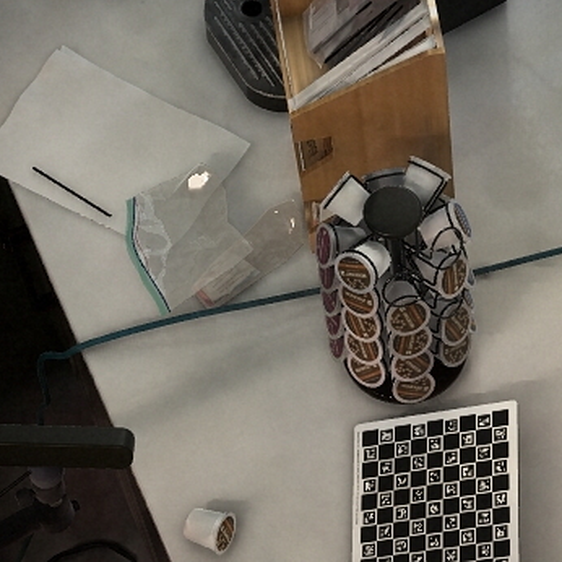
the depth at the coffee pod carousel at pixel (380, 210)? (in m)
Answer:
3.20
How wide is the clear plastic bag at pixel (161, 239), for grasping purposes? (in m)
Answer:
0.12
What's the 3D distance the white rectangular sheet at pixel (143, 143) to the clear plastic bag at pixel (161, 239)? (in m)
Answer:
0.15
